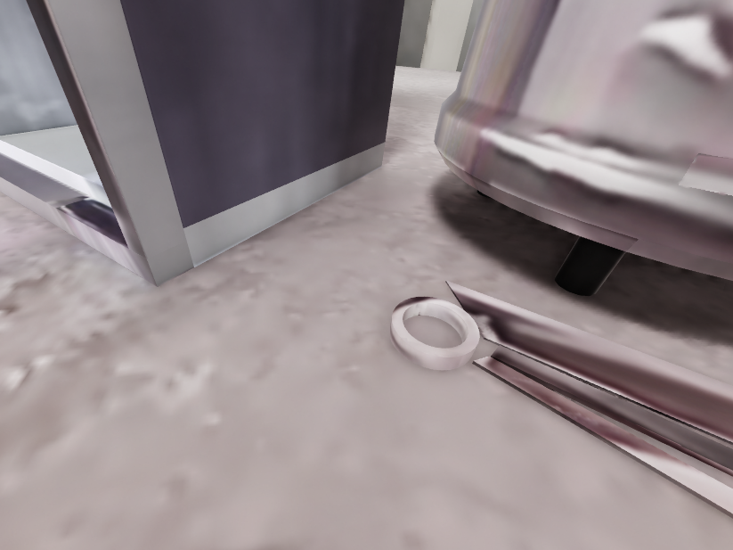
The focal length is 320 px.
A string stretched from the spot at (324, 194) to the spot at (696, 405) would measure 40.3 centimeters.
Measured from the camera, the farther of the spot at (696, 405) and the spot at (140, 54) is the spot at (696, 405).
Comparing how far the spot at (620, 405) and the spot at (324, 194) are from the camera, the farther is the spot at (324, 194).
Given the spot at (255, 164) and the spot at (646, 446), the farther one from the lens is the spot at (255, 164).
